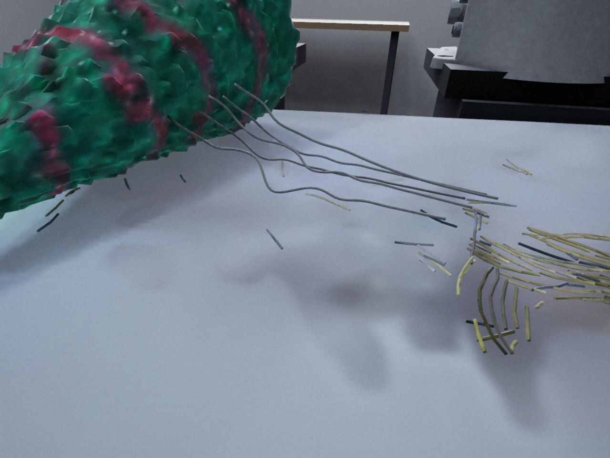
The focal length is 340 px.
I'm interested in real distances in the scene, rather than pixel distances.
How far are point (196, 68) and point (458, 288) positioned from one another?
0.12 metres

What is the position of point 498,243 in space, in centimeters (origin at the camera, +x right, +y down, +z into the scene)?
(6.3, 0.5, 11.1)

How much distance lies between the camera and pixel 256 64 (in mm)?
165

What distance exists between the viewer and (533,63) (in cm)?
28.2

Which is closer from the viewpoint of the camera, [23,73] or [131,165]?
[23,73]

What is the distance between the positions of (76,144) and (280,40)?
4.55 inches

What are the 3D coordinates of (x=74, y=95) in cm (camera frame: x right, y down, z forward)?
(-7.2, -4.2, 10.6)

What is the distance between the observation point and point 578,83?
0.28 m

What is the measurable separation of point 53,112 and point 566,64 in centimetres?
35.1

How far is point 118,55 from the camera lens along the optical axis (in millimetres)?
116

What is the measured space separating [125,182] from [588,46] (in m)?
0.35

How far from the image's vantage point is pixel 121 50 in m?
0.12

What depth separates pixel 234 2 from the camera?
148 mm

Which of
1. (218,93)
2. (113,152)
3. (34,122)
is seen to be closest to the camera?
(34,122)

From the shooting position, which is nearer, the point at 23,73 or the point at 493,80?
the point at 23,73

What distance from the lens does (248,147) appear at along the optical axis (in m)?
0.16

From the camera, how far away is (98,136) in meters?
0.11
